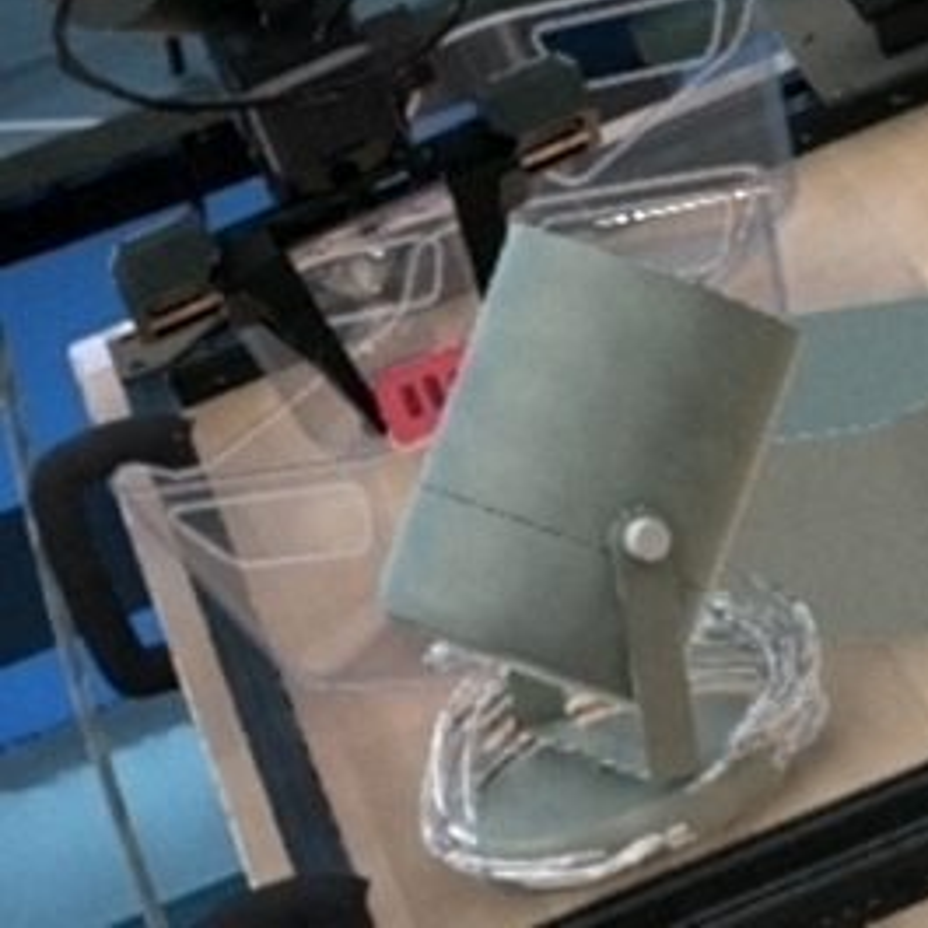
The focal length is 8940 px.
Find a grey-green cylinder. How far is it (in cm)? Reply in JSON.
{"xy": [604, 439], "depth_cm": 299.6}
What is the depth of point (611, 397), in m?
2.998
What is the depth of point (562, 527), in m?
2.993
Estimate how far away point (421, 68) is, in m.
3.241
